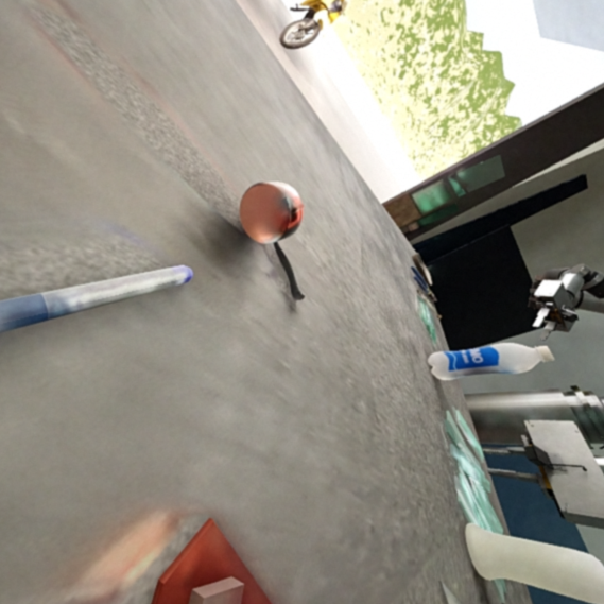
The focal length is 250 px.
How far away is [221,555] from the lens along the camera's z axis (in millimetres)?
176

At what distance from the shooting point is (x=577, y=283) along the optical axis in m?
0.946

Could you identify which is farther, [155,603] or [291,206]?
[291,206]

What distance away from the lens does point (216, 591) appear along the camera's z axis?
0.524ft

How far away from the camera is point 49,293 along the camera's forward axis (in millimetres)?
114

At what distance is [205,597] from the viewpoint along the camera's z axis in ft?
0.503

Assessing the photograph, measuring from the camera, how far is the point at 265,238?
0.264 metres

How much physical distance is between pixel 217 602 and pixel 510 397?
115.9 centimetres

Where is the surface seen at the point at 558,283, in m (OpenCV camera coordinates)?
(0.759, -0.101, 0.901)

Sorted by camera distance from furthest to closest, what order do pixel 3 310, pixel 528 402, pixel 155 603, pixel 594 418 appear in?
1. pixel 528 402
2. pixel 594 418
3. pixel 155 603
4. pixel 3 310

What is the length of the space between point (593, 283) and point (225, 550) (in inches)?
49.68

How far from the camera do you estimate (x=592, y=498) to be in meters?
0.555

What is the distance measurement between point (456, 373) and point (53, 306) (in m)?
0.737

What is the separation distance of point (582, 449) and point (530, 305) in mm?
847

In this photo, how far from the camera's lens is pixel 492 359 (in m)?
0.631

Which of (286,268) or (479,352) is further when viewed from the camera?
(479,352)

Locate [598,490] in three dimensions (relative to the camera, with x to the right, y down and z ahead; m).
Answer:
(0.462, 0.278, 0.557)

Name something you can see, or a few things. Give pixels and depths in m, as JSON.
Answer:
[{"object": "orange tape measure", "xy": [260, 217], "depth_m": 0.254}, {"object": "cream squeeze glue bottle", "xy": [566, 575], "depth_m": 0.454}, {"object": "pen", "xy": [127, 287], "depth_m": 0.146}, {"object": "white water bottle", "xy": [447, 369], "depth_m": 0.676}]
